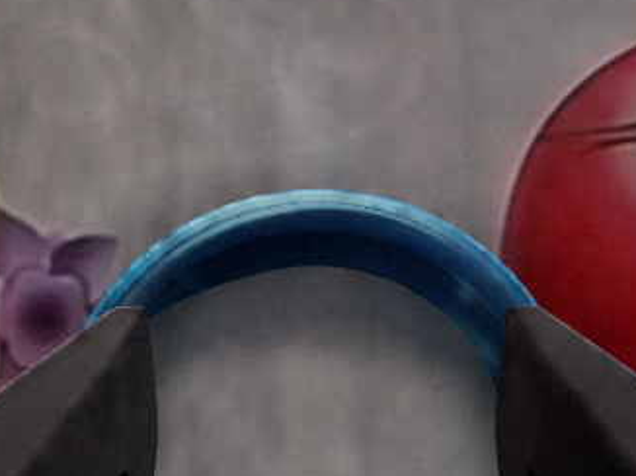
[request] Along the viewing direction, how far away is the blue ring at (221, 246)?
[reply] 13.4 cm.
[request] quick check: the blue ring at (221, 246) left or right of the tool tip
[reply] Left.
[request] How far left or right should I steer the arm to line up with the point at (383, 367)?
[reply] Right by 0.7 cm.
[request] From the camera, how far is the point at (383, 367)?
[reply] 13.3 cm.
